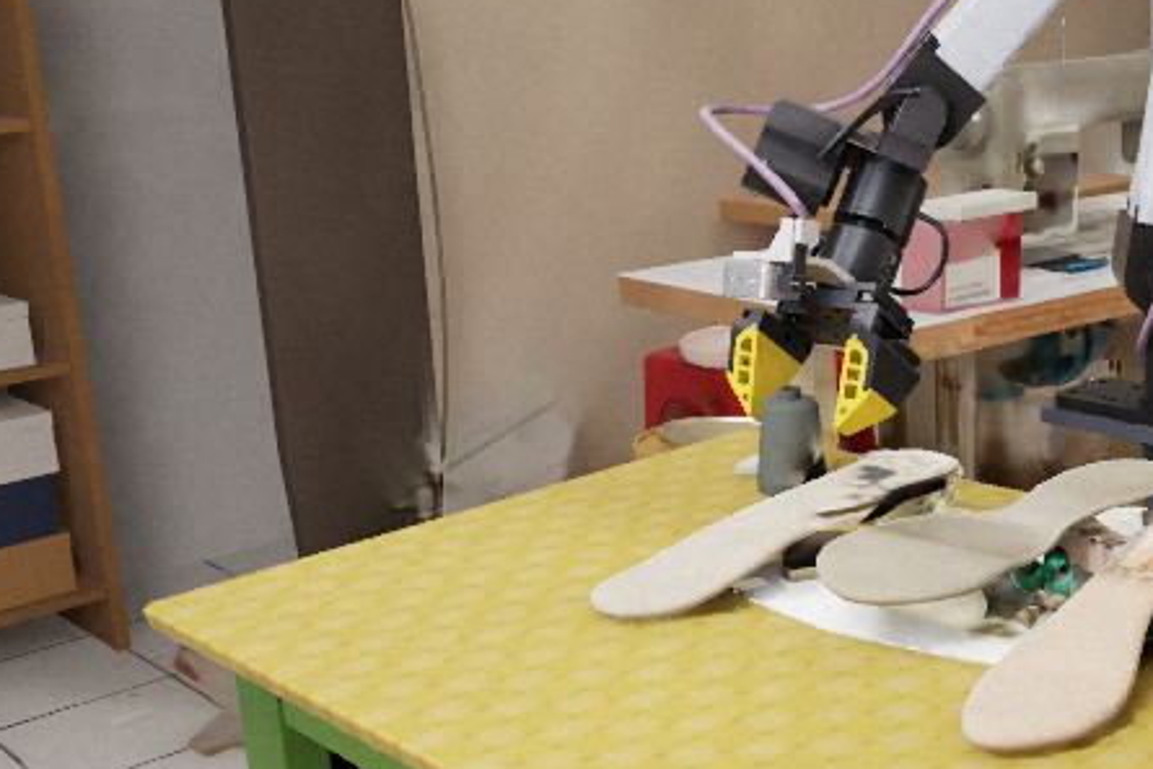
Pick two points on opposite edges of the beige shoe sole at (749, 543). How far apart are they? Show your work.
Actual size ≈ 24.7 cm
Endpoints: (590, 605), (961, 463)
Size in the image = √((961 − 590)² + (605 − 463)²) = 397 px
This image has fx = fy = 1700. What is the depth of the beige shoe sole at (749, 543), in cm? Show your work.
Depth = focal length × actual size ÷ size in the image = 1700 × 24.7 ÷ 397 = 105.8 cm
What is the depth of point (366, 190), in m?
2.51
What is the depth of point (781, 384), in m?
1.22
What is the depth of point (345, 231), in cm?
249.5
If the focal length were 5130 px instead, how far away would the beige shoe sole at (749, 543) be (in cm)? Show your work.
Depth = focal length × actual size ÷ size in the image = 5130 × 24.7 ÷ 397 = 319.2 cm
